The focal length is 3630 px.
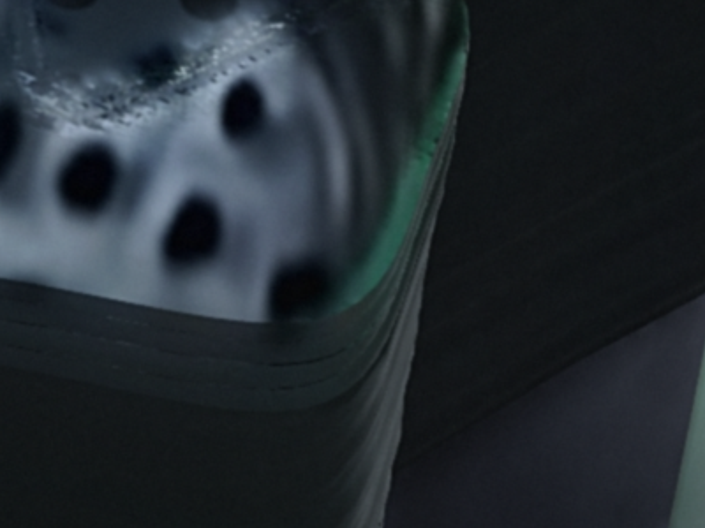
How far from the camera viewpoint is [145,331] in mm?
501

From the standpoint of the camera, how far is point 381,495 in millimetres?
561

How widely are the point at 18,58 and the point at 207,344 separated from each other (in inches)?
2.03

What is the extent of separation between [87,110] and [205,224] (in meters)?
0.025

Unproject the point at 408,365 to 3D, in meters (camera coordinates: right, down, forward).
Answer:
(0.008, 0.015, 0.555)

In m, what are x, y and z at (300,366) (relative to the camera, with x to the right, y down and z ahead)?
(-0.007, 0.014, 0.504)

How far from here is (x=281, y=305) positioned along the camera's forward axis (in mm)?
499

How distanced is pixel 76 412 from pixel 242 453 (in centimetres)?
2.4

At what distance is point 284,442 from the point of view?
1.687 feet

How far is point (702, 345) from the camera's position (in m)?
0.714

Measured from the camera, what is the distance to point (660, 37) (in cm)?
64.3

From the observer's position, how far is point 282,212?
507 mm

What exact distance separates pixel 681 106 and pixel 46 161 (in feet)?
0.613

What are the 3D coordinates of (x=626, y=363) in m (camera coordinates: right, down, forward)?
(0.053, 0.019, 0.711)

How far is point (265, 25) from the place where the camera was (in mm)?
526

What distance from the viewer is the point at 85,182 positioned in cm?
50.6
